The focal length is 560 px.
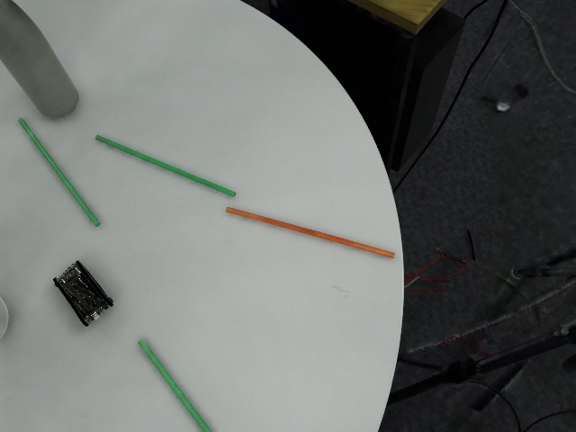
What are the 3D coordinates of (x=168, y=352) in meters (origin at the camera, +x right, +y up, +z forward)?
(-0.155, -0.177, 0.724)

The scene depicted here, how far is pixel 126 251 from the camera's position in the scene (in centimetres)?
79.1

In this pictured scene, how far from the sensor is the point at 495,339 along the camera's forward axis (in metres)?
1.432

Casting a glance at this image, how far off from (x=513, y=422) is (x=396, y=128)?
762 millimetres

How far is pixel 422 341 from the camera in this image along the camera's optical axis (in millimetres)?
1440

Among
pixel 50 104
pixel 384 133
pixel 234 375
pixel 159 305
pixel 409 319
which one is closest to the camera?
pixel 234 375

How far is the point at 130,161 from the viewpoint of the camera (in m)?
0.858

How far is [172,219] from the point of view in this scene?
81.0 cm

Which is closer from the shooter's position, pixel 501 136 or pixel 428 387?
pixel 428 387

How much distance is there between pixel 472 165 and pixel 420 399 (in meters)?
0.705

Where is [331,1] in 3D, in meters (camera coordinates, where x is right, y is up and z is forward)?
(0.107, 0.524, 1.361)

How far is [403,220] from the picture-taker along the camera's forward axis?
5.236 feet

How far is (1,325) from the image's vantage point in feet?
2.337

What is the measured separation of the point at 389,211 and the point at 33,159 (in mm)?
552

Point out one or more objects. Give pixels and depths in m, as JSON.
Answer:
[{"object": "grey bottle", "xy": [39, 65], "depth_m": 0.797}, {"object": "green stick", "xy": [66, 181], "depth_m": 0.839}, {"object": "orange stick", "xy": [288, 226], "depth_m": 0.786}]

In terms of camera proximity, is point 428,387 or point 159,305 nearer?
point 159,305

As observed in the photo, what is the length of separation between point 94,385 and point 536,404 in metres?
1.098

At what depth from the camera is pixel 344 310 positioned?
0.735 metres
